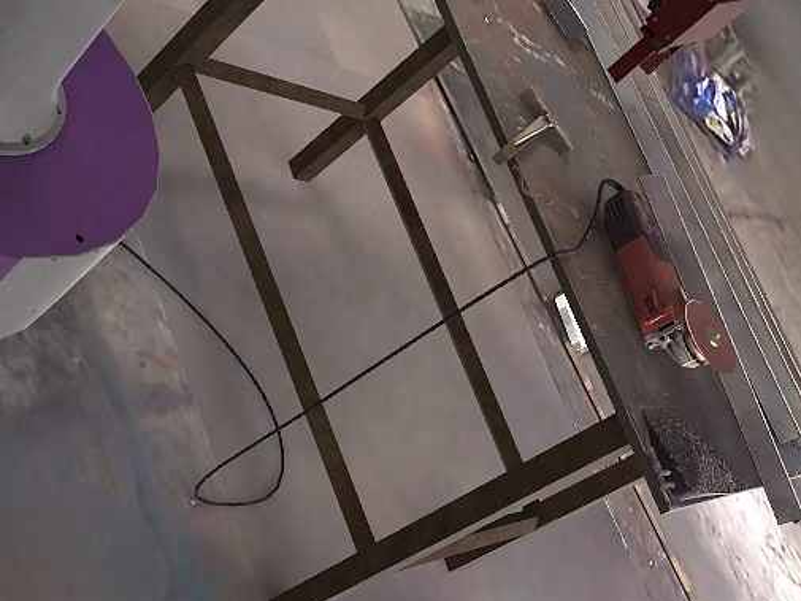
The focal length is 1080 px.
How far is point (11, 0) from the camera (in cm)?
124.2
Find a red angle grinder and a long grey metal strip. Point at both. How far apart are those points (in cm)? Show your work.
Red angle grinder: pixel (627, 208), depth ~ 143.6 cm
Long grey metal strip: pixel (738, 381), depth ~ 154.4 cm
Difference across the image ~ 28.5 cm
Depth difference = 154.4 - 143.6 = 10.8 cm
Total distance = sqrt(difference across the image**2 + depth difference**2) = sqrt(28.5**2 + 10.8**2) = 30.5 cm
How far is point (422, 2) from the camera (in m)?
3.172
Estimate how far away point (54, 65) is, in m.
1.334
